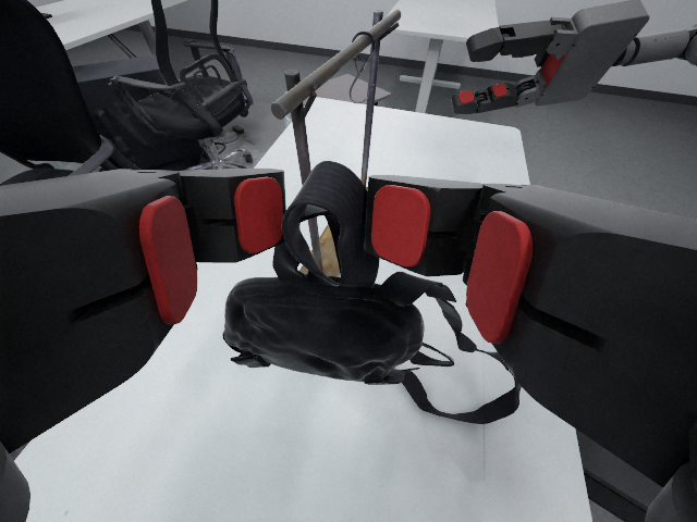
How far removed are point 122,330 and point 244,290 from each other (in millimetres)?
163

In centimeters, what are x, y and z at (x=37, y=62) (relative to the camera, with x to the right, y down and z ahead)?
(-95.9, -61.3, 85.2)

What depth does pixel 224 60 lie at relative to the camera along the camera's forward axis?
4.929 ft

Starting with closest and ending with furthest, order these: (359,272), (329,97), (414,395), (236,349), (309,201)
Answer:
(309,201) < (359,272) < (236,349) < (414,395) < (329,97)

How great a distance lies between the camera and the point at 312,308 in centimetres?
21.6

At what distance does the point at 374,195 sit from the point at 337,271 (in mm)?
460

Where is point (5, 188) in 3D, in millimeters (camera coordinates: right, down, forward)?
(-79, -17, 64)

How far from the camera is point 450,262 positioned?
0.120 meters

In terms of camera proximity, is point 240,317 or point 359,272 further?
point 240,317

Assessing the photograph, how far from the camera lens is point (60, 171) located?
111.9 centimetres

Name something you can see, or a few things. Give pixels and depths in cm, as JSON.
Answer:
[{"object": "chair", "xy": [195, 34], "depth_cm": 132.2}, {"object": "brown bar", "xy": [306, 86], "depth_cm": 28.7}, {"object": "black backpack", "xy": [357, 325], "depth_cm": 22.9}]

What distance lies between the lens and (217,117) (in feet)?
4.807

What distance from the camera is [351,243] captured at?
15.9 cm

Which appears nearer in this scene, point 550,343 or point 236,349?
point 550,343

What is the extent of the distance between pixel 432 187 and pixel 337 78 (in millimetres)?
1544

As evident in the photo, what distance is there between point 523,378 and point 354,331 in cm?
17.5

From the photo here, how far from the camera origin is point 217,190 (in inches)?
4.47

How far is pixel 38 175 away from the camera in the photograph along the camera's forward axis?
3.608ft
